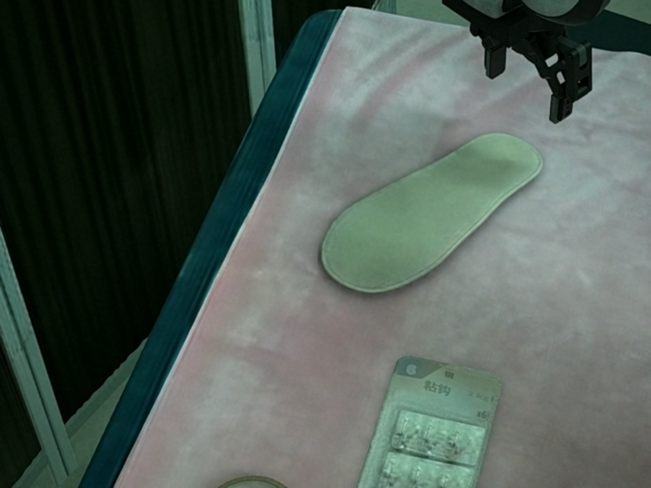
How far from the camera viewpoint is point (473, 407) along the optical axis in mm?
1219

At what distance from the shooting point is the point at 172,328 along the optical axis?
129.5cm

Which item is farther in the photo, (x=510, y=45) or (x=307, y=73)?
(x=307, y=73)

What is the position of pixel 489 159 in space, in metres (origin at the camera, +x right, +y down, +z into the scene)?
(0.173, -0.089, 1.415)

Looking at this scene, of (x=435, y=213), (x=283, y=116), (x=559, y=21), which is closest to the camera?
(x=559, y=21)

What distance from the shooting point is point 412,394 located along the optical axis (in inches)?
48.44

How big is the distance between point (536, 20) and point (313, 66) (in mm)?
349

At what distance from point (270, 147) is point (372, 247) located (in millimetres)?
190

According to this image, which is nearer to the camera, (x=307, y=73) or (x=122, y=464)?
(x=122, y=464)

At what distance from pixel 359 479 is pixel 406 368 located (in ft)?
0.413

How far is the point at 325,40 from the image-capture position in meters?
1.562

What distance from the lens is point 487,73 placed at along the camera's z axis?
139.5cm

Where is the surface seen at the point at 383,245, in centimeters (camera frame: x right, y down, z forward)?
(5.8, 0.2, 133.8)

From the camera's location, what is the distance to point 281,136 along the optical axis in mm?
1462

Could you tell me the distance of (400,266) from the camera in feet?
4.328

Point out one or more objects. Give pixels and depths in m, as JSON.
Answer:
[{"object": "shoe insole", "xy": [442, 203], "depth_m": 1.373}]

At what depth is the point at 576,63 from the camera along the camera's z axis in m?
1.269

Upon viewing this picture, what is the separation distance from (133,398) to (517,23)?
492 mm
